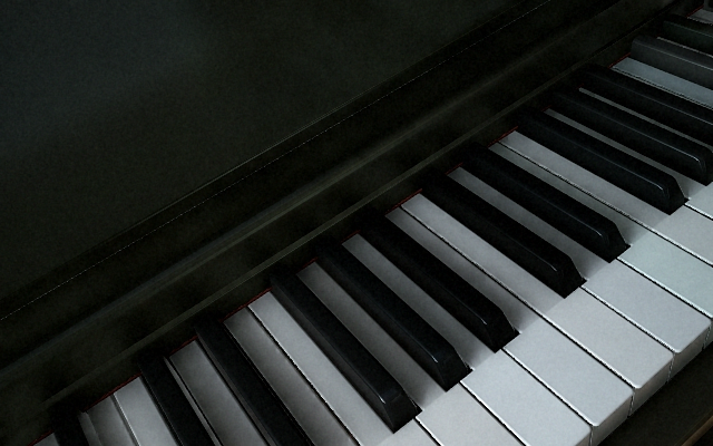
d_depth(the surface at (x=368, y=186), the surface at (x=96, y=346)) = 4.9 centimetres
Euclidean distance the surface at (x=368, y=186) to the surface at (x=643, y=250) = 13.1 centimetres
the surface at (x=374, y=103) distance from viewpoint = 31.1 centimetres
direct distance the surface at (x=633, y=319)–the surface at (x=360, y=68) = 15.8 centimetres
